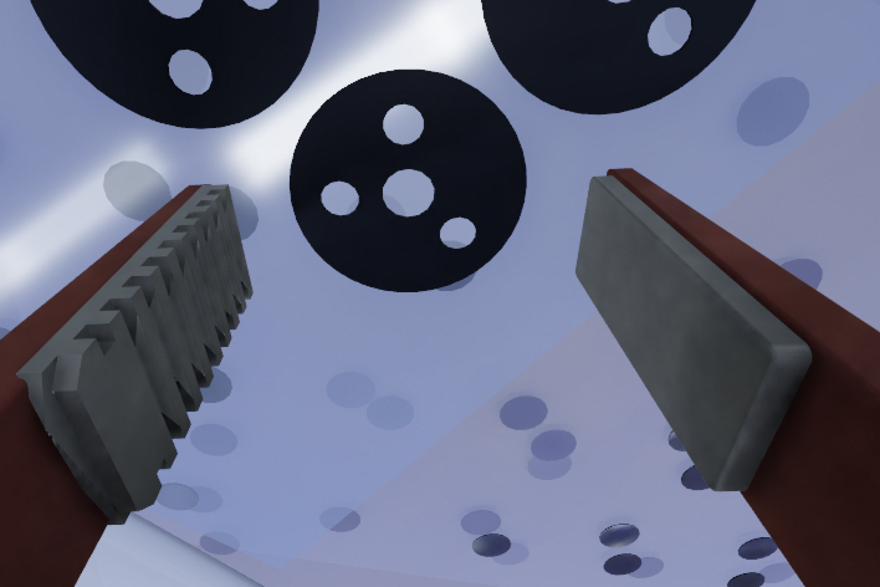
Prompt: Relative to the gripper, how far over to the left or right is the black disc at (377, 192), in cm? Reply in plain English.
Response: 0.6 centimeters to the left or so.

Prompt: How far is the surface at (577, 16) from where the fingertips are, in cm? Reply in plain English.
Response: Distance is 4.5 centimeters.

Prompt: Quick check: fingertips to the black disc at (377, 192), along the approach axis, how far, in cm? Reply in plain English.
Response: 1.8 centimeters.

